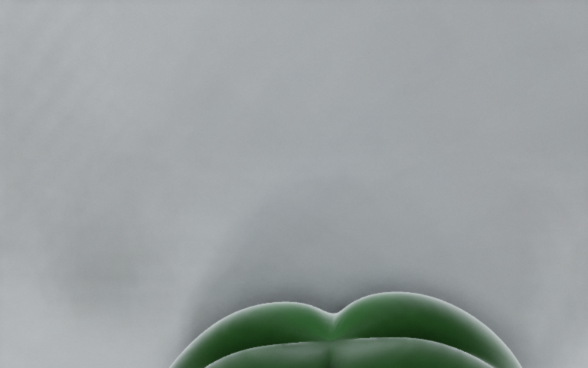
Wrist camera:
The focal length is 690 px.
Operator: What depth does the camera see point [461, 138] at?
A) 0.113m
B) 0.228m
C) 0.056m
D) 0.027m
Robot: A) 0.113m
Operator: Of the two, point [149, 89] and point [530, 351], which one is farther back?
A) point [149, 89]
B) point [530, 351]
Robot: B) point [530, 351]
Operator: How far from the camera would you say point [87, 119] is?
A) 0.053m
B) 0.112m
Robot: B) 0.112m
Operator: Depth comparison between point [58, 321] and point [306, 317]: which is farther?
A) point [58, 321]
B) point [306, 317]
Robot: A) point [58, 321]
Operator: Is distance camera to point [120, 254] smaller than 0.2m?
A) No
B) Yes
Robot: B) Yes
